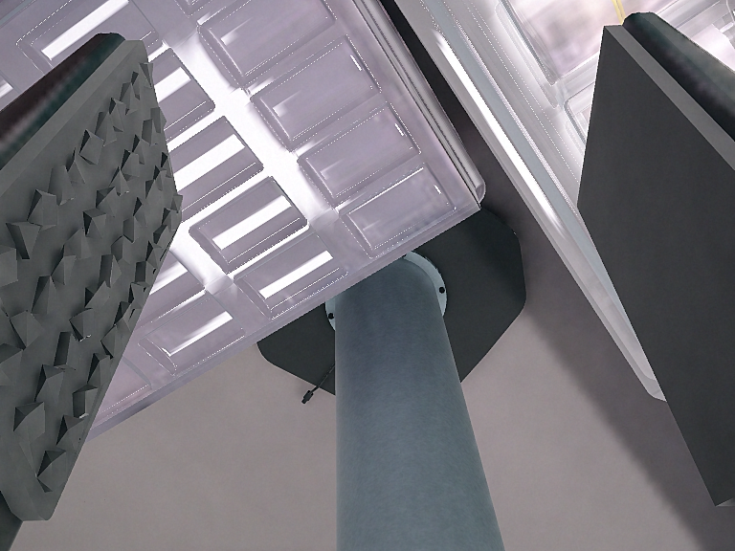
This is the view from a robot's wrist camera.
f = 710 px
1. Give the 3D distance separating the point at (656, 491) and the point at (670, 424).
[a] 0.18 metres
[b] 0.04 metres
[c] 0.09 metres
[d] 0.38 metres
a
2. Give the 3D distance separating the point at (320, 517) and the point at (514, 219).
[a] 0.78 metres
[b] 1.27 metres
a
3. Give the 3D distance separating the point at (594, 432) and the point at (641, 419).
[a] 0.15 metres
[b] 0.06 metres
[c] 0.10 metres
c
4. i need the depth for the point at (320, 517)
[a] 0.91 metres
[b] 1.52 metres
b
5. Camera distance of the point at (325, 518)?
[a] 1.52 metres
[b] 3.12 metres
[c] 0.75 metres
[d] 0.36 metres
a
